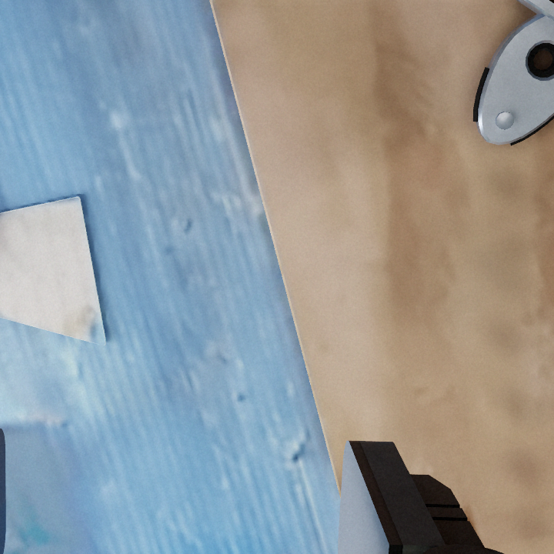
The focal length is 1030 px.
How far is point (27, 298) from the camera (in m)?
0.29
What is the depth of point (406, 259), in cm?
26.5
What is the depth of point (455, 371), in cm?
27.1
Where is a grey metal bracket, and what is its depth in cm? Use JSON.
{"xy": [515, 78], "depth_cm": 25.0}
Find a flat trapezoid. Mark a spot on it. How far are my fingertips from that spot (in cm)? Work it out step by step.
Where the fingertips would meet: at (171, 504), depth: about 15.3 cm
Flat trapezoid: at (5, 282), depth: about 29.0 cm
Ahead = object depth - fingertip depth = 29.0 - 15.3 = 13.7 cm
Right of the fingertips: about -5.3 cm
Down from the fingertips: about -3.2 cm
Distance = sqrt(ahead^2 + right^2 + down^2) = sqrt(13.7^2 + (-5.3)^2 + (-3.2)^2) = 15.0 cm
